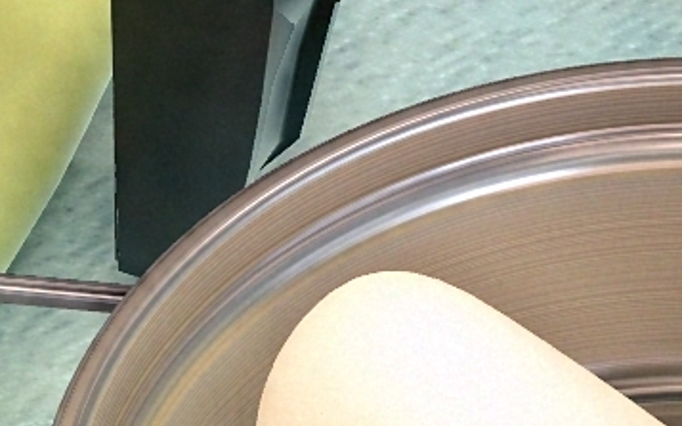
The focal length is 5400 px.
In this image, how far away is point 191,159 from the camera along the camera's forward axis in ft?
1.670

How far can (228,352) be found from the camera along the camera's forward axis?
40.5cm

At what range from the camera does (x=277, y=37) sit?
499 mm

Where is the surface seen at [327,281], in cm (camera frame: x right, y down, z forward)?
(-0.1, 0.5, 41.1)

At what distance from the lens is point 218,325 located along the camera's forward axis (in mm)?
404

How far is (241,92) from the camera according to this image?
19.74 inches

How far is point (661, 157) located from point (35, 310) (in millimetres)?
117

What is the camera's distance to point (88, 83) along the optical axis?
0.533m

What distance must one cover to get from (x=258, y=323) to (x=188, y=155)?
0.338 ft

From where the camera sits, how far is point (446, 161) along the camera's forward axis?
414 mm

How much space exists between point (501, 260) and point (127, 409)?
3.9cm

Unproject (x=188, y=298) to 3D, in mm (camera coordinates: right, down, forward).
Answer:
(-11, 6, 401)

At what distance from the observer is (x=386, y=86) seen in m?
0.548

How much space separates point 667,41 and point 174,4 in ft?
0.247

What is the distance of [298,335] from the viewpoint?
0.391 metres

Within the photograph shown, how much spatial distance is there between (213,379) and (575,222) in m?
0.034

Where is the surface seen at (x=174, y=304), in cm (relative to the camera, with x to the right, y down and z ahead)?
(-1.2, 0.7, 40.0)
